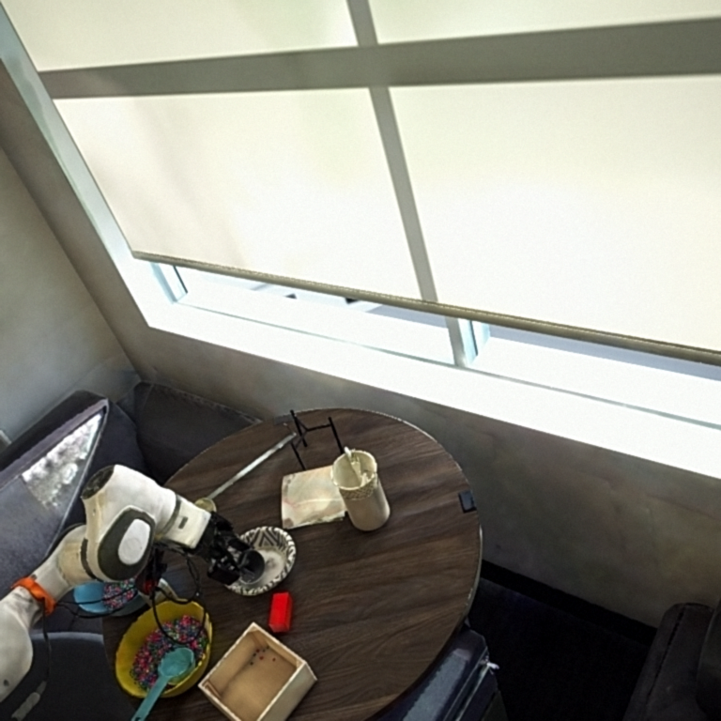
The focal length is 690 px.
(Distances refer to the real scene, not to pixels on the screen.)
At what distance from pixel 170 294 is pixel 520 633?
1707 millimetres

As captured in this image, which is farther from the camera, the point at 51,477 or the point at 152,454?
the point at 152,454

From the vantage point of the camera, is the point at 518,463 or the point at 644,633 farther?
the point at 644,633

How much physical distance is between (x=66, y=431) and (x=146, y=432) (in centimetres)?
27.0

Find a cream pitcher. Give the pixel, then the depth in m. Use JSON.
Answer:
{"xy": [375, 502], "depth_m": 1.304}

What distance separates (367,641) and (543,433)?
2.441ft

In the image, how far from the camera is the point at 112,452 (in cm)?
243.9

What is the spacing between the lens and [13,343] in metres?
2.46

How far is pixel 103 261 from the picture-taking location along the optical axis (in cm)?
242.1

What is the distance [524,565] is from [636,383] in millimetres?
763

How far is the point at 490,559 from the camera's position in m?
2.25

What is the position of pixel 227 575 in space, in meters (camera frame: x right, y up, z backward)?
(-0.235, -0.381, -1.217)

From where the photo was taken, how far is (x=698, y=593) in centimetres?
176.3

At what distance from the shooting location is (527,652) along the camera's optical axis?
6.976 feet

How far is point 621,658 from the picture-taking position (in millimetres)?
2044

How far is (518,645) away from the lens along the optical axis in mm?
2151

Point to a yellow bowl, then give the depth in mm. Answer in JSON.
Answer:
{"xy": [134, 636], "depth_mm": 1237}

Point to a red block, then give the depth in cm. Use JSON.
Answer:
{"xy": [279, 606], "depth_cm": 123.6}

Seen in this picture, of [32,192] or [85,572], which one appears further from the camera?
[32,192]

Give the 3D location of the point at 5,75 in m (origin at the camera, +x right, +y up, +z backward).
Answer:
(-1.035, 0.830, -2.002)

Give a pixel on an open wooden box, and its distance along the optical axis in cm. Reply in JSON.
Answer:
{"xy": [247, 684], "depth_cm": 116.6}

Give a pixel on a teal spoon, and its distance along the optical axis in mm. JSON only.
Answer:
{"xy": [176, 659], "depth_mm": 1196}
